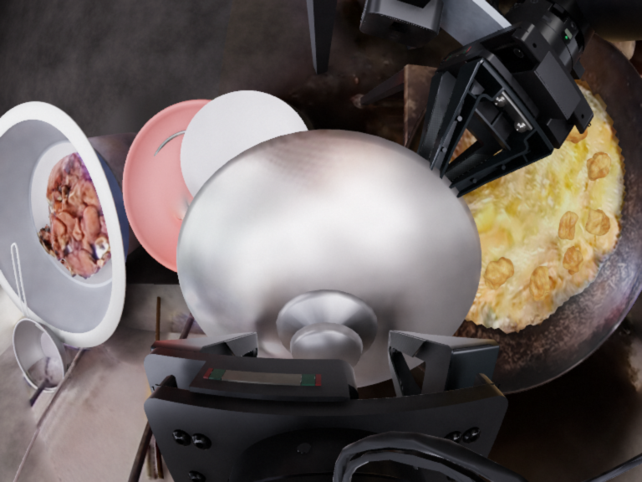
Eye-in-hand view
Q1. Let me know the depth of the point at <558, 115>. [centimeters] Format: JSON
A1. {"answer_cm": 10.1}

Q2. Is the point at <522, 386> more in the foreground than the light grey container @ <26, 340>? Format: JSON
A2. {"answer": true}

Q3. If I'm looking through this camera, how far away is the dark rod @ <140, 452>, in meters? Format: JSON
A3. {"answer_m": 0.427}

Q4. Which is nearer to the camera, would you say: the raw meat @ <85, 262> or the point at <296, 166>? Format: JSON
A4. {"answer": "point at <296, 166>"}

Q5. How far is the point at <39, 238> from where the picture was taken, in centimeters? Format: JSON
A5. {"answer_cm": 66.2}

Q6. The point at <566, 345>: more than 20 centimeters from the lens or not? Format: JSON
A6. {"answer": true}

